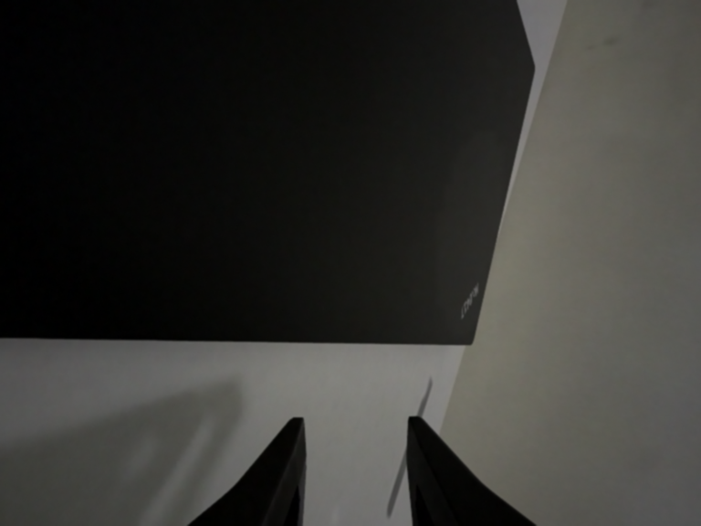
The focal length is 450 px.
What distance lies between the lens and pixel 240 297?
12.0 cm

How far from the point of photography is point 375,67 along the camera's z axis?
6.08 inches

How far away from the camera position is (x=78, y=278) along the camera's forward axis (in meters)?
0.08

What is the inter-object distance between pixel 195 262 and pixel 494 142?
0.23 metres

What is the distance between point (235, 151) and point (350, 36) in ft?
0.20

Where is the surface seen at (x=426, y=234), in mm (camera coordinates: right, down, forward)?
(37, -14, 218)

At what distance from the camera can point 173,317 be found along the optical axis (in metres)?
0.10

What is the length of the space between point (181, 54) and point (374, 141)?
0.270 feet

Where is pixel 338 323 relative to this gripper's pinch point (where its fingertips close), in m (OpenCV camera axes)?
(-0.006, -0.020, 0.055)

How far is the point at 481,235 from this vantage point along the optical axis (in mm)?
295

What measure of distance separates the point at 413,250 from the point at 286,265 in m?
0.09

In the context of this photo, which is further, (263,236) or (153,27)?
(263,236)

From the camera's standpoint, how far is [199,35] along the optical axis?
9.6 centimetres

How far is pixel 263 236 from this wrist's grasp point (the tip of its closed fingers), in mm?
57

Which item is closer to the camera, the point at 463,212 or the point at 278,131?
the point at 278,131

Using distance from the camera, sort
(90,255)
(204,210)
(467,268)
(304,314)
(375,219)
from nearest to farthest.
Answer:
(90,255)
(204,210)
(304,314)
(375,219)
(467,268)

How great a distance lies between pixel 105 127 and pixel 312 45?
66 millimetres

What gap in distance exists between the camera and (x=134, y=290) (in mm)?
94

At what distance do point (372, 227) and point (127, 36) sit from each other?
0.11 m

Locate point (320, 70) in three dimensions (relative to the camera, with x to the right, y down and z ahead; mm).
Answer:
(-9, -56, 131)

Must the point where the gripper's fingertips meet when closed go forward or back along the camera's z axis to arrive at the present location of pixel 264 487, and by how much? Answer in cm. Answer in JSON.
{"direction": "back", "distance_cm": 3.6}

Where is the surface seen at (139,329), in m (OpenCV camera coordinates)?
(-0.045, 0.014, 0.096)

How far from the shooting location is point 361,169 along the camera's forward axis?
159 mm

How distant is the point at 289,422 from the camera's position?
10.2cm

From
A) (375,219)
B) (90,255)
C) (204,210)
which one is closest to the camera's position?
(90,255)

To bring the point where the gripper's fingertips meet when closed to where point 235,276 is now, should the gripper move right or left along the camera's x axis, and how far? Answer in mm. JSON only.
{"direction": "left", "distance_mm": 31}

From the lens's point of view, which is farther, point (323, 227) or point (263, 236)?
point (323, 227)
